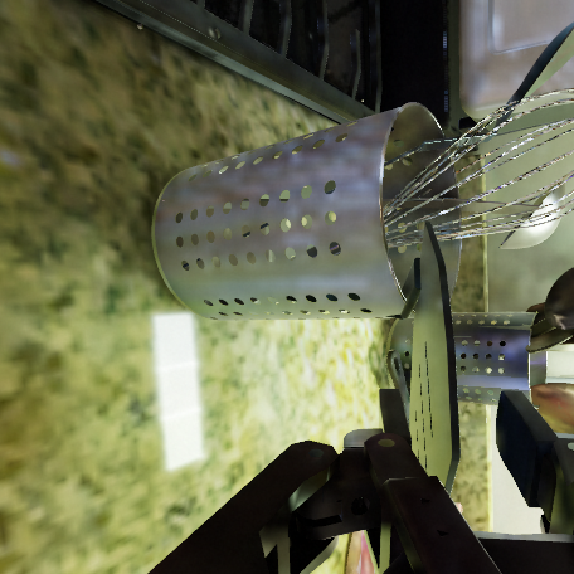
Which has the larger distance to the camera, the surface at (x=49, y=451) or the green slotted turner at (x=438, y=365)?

The surface at (x=49, y=451).

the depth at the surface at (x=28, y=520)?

26.5 cm.

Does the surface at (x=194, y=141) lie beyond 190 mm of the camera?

Yes.

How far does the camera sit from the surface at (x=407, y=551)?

7.5 cm.

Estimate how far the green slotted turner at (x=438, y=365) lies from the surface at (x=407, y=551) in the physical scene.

8.8 cm.

